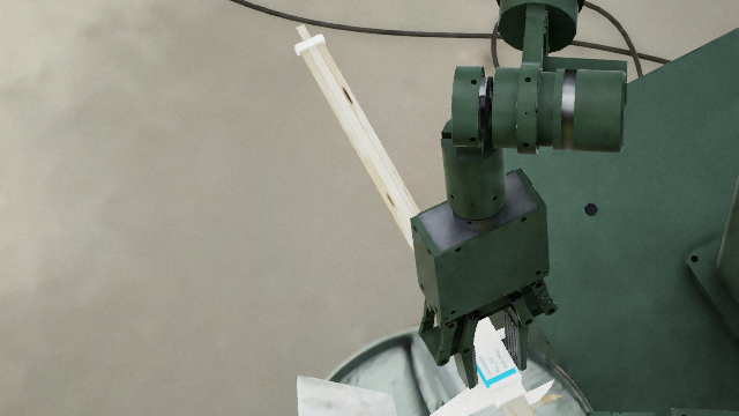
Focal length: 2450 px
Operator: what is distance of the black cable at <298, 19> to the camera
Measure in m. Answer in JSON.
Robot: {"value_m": 2.68}
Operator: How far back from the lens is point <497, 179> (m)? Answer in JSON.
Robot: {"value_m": 1.72}
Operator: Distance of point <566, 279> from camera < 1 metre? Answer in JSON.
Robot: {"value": false}
